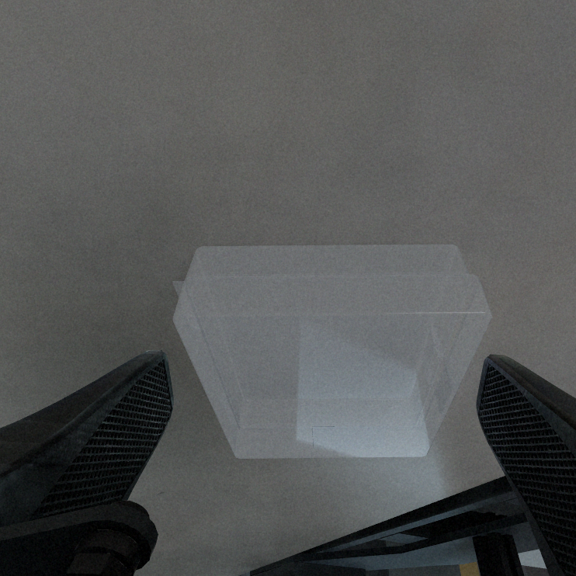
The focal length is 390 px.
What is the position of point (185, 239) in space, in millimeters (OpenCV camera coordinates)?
(-33, -16, 134)

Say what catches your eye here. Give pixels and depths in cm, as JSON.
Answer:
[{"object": "translucent case", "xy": [241, 317], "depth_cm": 11.1}]

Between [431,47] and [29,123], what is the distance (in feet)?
0.33

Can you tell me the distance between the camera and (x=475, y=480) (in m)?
0.30

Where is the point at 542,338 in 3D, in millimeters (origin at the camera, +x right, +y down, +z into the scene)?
(111, 22, 162)

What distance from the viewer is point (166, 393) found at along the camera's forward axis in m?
0.13

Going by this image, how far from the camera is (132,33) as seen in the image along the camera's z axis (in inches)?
3.54

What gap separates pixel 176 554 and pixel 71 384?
435mm

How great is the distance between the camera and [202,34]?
0.09 meters

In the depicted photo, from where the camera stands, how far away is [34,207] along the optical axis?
128mm

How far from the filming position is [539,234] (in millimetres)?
121

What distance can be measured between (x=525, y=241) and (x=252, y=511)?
350 mm

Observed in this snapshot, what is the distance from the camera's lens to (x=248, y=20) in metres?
0.09

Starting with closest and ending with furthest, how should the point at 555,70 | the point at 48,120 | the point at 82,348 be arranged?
the point at 555,70 < the point at 48,120 < the point at 82,348

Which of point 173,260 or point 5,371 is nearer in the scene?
point 173,260

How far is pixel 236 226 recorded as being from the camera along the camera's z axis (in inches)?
5.04

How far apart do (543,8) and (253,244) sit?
97 mm

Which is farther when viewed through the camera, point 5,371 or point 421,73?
point 5,371
